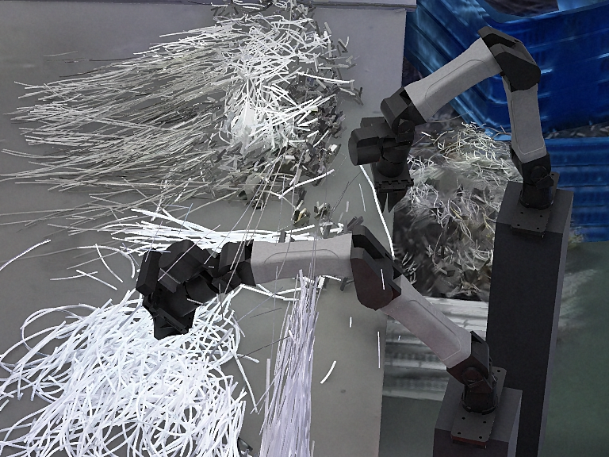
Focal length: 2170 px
- pixel (499, 176) to pixel (70, 185) straight line (metres): 1.02
- real distance pixel (586, 74) to pixel (407, 103) (metres): 1.18
- pixel (567, 87) → pixel (240, 269) length (metres): 1.69
- camera depth of pixel (70, 185) (metres): 4.54
- pixel (369, 257) vs pixel (586, 74) farther: pixel (586, 74)
- sensor-to-pixel (567, 87) distance (metres): 5.29
